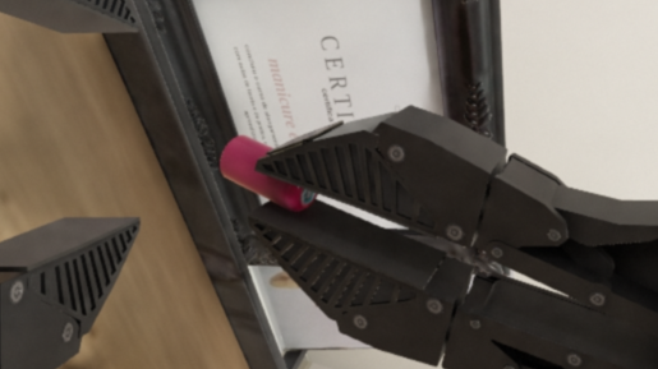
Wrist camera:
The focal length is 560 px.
<question>Do you know how far the fingertips are from the spot at pixel [69, 120]? Give it in inches.</question>
<answer>roughly 5.2 inches</answer>
